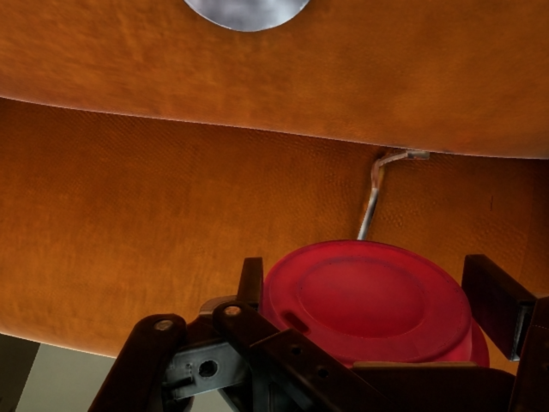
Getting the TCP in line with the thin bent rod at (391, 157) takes 45 millimetres right and 27 millimetres up.
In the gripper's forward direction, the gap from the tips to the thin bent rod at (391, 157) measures 122 millimetres.
